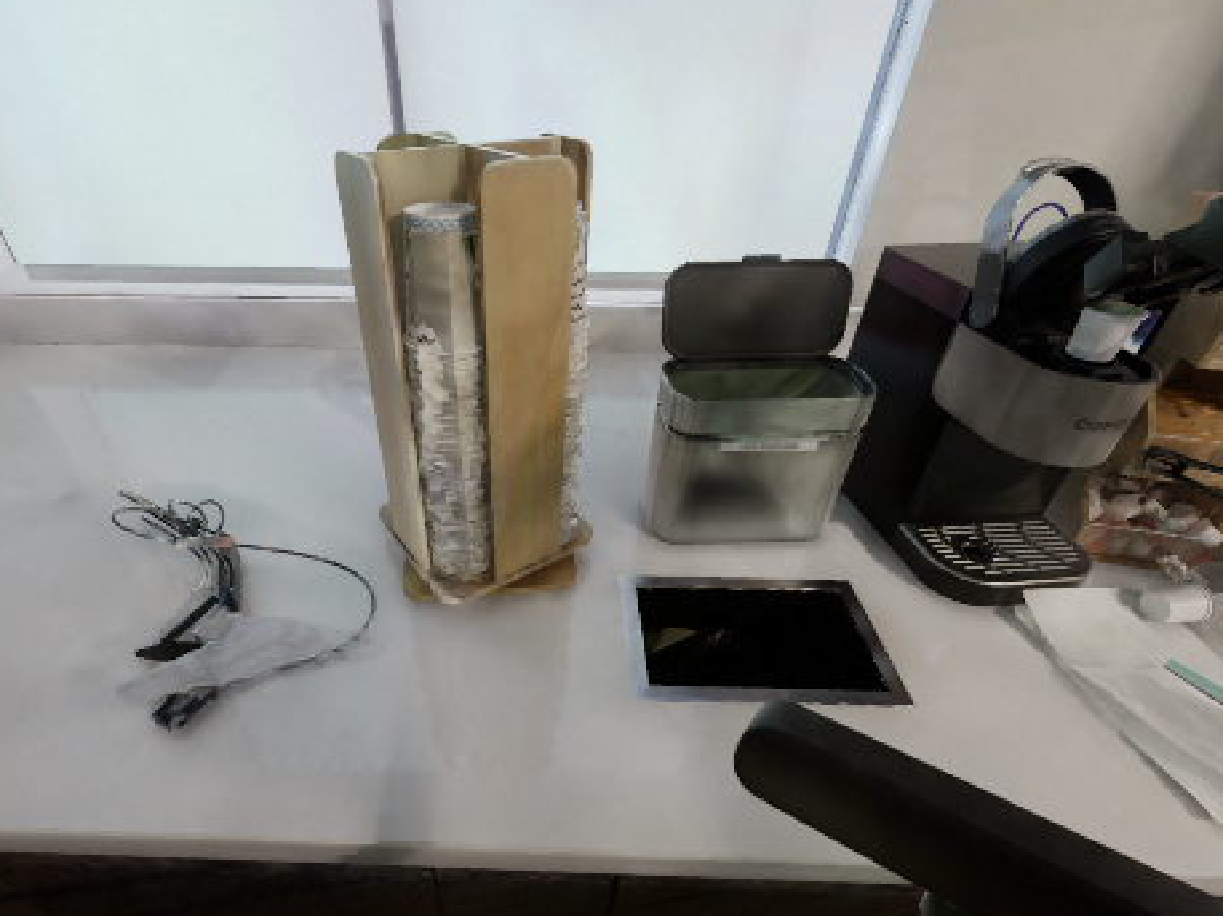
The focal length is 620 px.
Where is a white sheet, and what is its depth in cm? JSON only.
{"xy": [1069, 623], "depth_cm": 70.5}
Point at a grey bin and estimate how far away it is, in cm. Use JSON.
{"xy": [778, 458], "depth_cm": 74.8}
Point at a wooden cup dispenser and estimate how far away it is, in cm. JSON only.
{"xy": [540, 233], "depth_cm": 52.2}
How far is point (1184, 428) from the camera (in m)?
0.721
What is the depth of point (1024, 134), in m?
1.069
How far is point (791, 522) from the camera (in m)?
0.812
